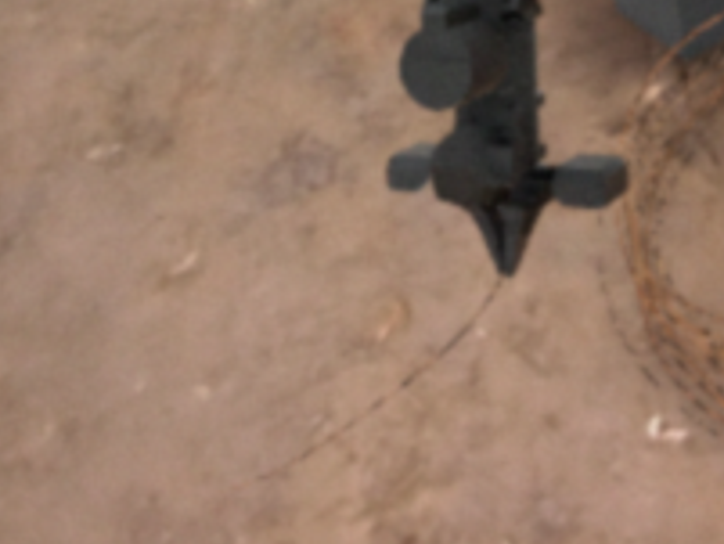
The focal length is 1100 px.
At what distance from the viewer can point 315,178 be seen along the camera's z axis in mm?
1319

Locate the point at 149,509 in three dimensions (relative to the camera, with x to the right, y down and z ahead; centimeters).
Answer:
(-20.5, 23.2, 109.1)

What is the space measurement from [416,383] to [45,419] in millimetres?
425

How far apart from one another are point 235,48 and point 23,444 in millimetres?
637

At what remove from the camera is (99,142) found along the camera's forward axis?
4.964 ft

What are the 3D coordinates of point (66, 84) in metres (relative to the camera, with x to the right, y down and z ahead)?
(-0.423, -0.271, 1.617)

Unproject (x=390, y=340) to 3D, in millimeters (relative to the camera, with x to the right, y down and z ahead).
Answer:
(31, 69, 1112)

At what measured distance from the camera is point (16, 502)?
114.6cm

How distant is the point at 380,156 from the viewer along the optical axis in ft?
4.271

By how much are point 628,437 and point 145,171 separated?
75.6cm

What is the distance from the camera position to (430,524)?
0.958 metres

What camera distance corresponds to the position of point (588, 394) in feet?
3.261

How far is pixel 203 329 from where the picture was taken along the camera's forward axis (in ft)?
4.015

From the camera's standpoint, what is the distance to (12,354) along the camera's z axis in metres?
1.291

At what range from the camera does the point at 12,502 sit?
114.8 centimetres
